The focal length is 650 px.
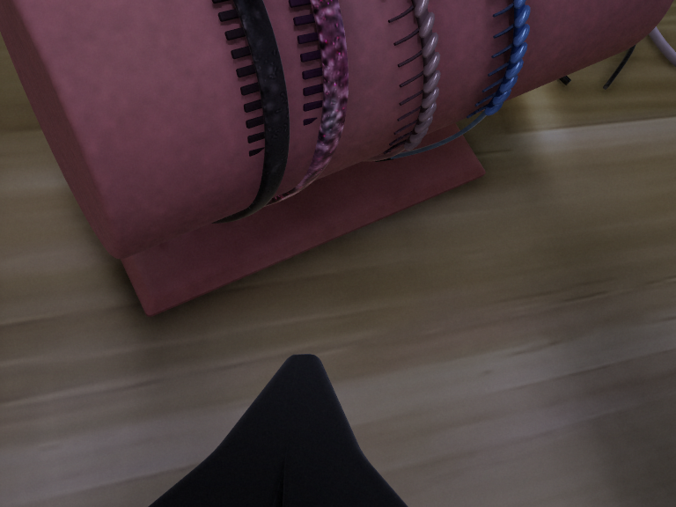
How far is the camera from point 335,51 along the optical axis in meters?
0.209

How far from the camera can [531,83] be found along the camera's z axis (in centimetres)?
29.0

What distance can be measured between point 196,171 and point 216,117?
0.061ft

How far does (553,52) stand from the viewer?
275mm

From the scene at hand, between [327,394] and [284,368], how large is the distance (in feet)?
0.039

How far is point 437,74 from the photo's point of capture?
0.238m

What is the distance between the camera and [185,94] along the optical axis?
0.194m

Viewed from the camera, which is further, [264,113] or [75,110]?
[264,113]

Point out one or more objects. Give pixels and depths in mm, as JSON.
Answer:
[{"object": "blue headband", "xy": [520, 34], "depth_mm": 246}, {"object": "silver comb headband", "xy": [429, 91], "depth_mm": 240}, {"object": "mottled pink headband", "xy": [328, 24], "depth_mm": 205}, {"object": "black toothed headband", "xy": [267, 66], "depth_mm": 199}]

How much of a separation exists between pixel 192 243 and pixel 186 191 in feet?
0.540

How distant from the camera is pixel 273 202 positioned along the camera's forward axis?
0.901 feet

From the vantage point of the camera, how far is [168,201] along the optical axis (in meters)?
0.210

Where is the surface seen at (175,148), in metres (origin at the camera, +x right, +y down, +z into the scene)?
(-0.049, -0.032, 0.199)

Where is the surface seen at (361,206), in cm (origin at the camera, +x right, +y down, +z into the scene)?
(1.4, -2.9, 40.6)

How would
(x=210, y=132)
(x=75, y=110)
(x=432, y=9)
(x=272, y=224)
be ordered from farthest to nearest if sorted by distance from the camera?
1. (x=272, y=224)
2. (x=432, y=9)
3. (x=210, y=132)
4. (x=75, y=110)

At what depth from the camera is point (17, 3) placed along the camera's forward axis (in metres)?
0.178

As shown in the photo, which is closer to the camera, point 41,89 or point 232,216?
point 41,89

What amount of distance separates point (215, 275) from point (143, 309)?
0.140ft
